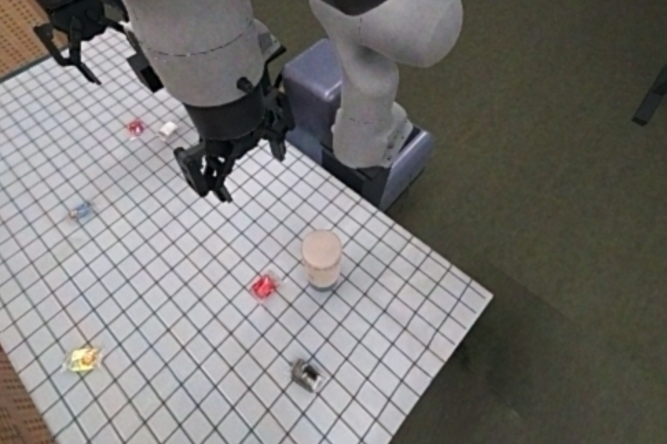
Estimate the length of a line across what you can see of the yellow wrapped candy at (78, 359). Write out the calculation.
Actual size ≈ 7.2 cm
Endpoints: (63, 361), (103, 356)
Size in the image = √((103 − 63)² + (361 − 356)²) = 40 px
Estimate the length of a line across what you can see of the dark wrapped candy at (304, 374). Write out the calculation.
Actual size ≈ 6.9 cm
Endpoints: (288, 363), (320, 386)
Size in the image = √((320 − 288)² + (386 − 363)²) = 39 px
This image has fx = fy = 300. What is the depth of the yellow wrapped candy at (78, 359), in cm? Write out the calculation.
Depth = focal length × actual size / size in the image = 300 × 7.2 / 40 = 54.0 cm
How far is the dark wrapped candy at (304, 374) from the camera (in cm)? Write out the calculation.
Depth = focal length × actual size / size in the image = 300 × 6.9 / 39 = 53.1 cm
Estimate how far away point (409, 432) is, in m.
1.10
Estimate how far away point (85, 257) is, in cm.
65.3
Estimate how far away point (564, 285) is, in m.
1.33
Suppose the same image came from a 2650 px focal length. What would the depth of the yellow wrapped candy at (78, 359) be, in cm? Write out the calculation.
Depth = focal length × actual size / size in the image = 2650 × 7.2 / 40 = 477.0 cm
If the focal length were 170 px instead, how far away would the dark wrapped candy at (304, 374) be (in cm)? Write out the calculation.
Depth = focal length × actual size / size in the image = 170 × 6.9 / 39 = 30.1 cm
